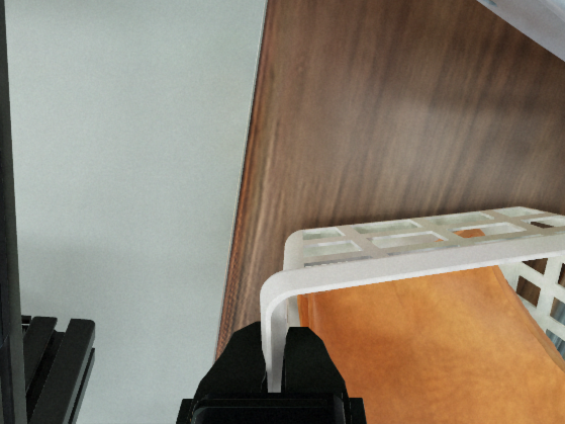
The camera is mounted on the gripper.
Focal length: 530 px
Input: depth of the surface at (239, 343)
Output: 159 millimetres
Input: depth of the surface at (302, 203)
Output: 238 millimetres
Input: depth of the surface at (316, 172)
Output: 231 millimetres
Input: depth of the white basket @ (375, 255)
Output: 171 millimetres
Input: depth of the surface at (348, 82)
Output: 214 millimetres
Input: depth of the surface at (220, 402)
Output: 102 millimetres
